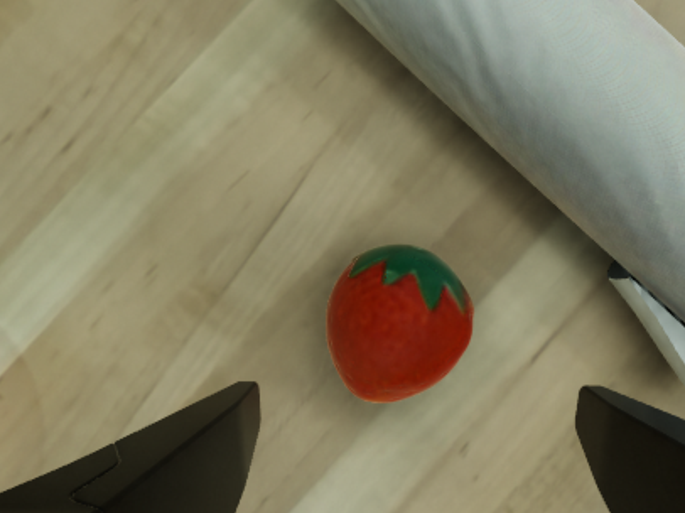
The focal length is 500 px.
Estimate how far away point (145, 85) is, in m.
0.175
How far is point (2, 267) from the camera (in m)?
0.172
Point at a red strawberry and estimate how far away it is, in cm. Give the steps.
Position in the image: (395, 346)
Opposite edges: (362, 251), (430, 387)
Size in pixels = sqrt((430 - 362)^2 + (387 - 251)^2) = 152 px
Physical size ≈ 4.5 cm
Distance = focal length * physical size / size in pixels = 500 * 4.5 / 152 = 14.8 cm
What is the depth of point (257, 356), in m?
0.173
